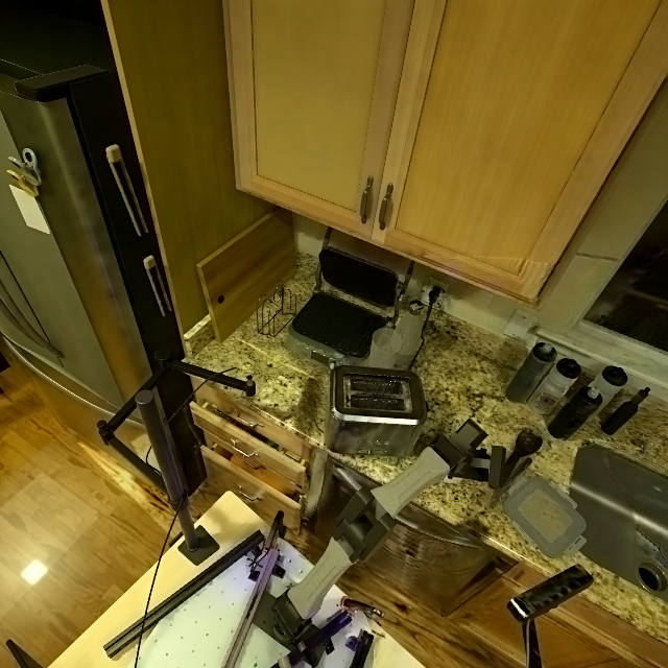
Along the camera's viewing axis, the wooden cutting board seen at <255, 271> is 5 feet out.
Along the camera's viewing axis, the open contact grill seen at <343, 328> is 5 feet out.
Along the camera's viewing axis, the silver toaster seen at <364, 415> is 4 feet out.
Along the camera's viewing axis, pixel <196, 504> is 7 feet out.
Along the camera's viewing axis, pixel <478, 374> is 5 feet out.
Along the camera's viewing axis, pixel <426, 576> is 5 feet out.
